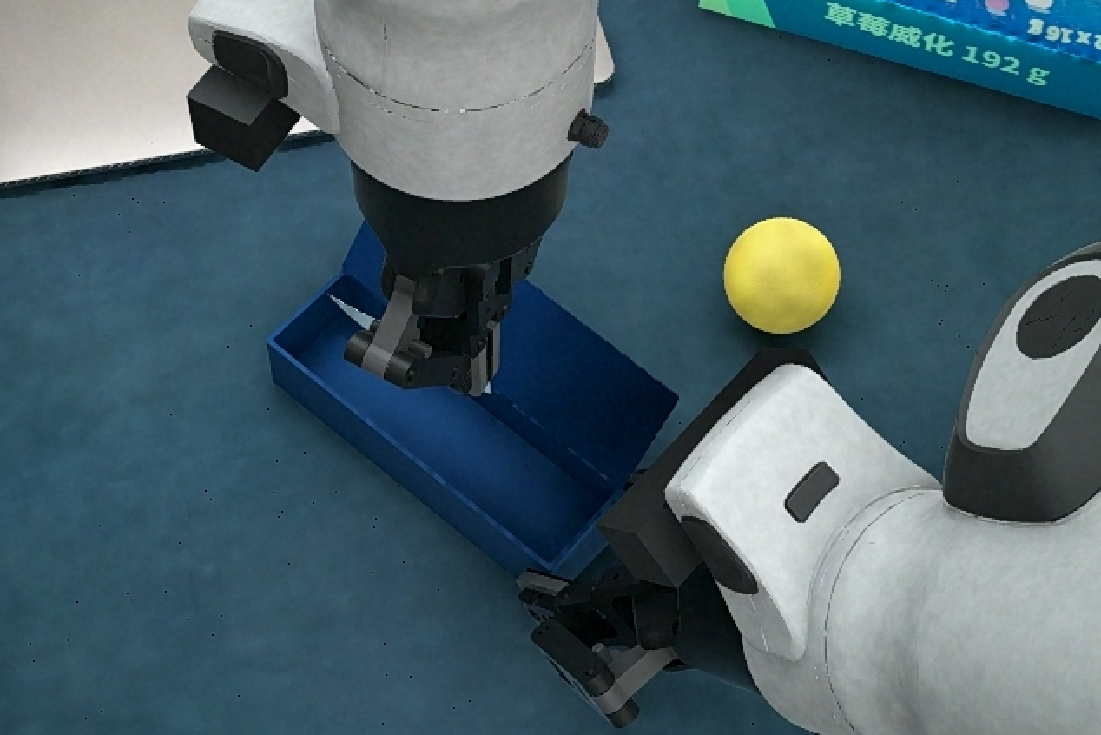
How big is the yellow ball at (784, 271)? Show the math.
Physical span ≈ 5.0 cm
Edge pixels: (740, 316), (822, 234)
Span in pixels = √((822 - 740)² + (316 - 234)²) = 116 px
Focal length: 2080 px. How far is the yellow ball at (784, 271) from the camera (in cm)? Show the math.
Depth = focal length · physical span / span in pixels = 2080 · 5.0 / 116 = 89.7 cm
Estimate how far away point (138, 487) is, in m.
0.89
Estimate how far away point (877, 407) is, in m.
0.92
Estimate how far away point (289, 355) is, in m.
0.88
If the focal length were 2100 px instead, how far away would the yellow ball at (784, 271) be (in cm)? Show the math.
Depth = focal length · physical span / span in pixels = 2100 · 5.0 / 116 = 90.5 cm
